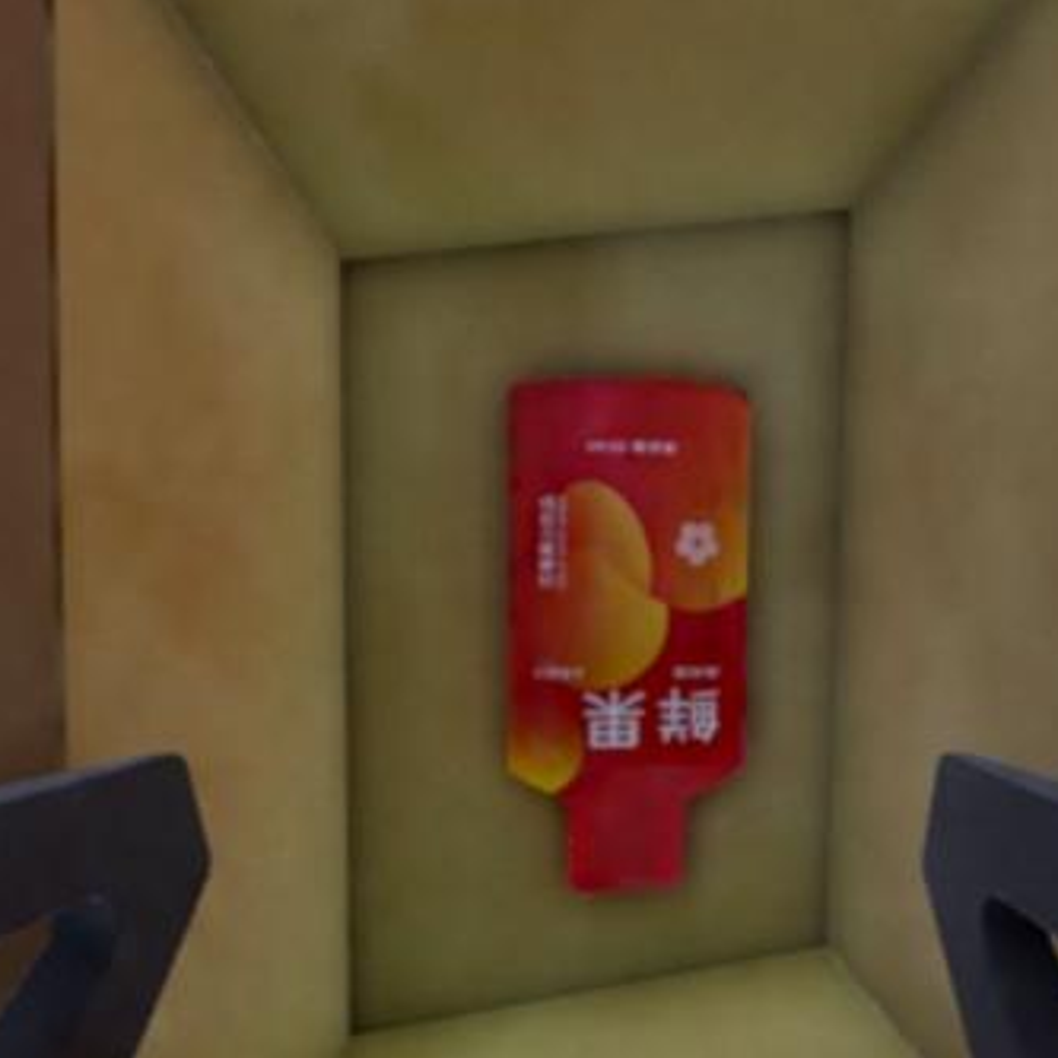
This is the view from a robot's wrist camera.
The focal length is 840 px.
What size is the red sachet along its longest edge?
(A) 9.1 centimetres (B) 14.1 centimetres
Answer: B
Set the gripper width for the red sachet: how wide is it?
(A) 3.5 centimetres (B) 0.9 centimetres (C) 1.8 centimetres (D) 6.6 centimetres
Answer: D
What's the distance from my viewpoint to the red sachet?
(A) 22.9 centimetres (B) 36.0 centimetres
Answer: A
